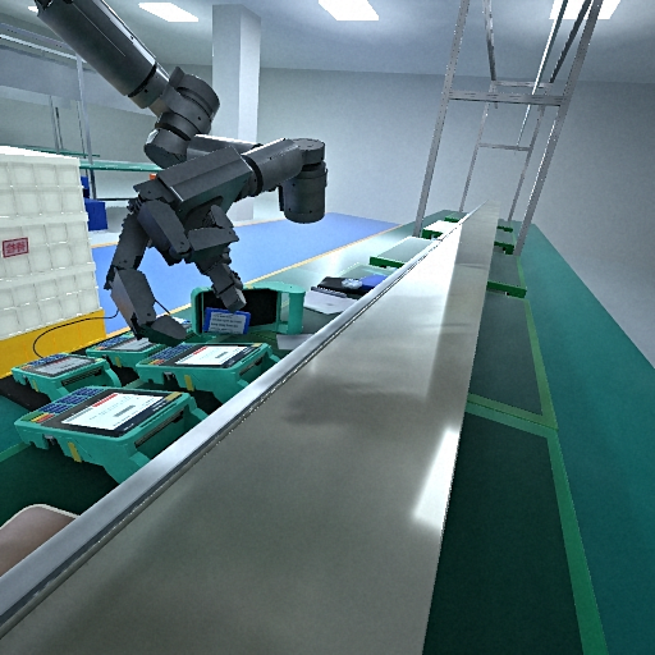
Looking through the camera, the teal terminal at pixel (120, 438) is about 0.280 m away.
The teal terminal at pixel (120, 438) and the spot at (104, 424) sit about 0.038 m from each other.
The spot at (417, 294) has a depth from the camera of 0.601 m.
